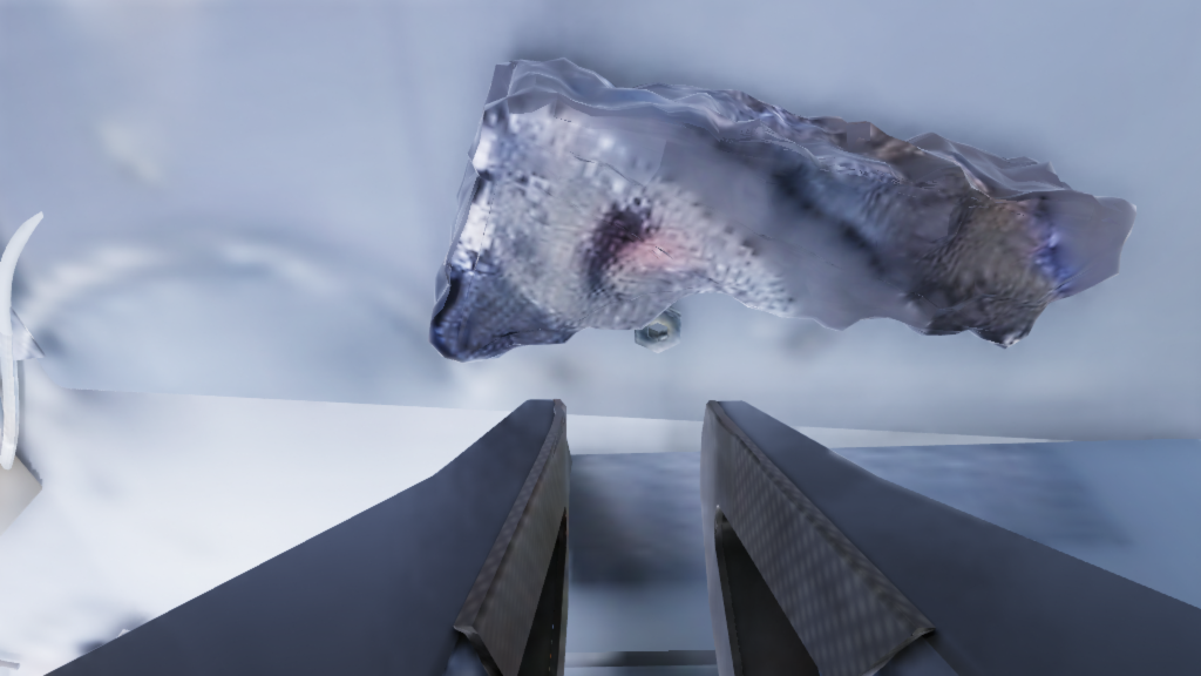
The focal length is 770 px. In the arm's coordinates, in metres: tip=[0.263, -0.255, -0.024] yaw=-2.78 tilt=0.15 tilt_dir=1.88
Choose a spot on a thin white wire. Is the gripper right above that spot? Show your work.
Thin white wire: pixel (8, 400)
Spot straight below the gripper: (628, 262)
Offset right in the picture ≈ -0.122 m
Offset up in the picture ≈ -0.032 m
Picture right, in the arm's axes = (cos(yaw), sin(yaw)) = (cos(-2.78), sin(-2.78)) = (-0.935, -0.354)
Picture up, in the arm's axes = (-sin(yaw), cos(yaw)) = (0.354, -0.935)
Move = offset right · picture right + offset up · picture up = -0.122 · (-0.935, -0.354) + (-0.032) · (0.354, -0.935) = (0.103, 0.073) m
Target = tip + move = (0.263, -0.255) + (0.103, 0.073) = (0.366, -0.182) m
Distance to move = √(0.103² + 0.073²) = 0.126 m
Lined up (within 0.02 m)? 0.126 ≥ 0.02, so no
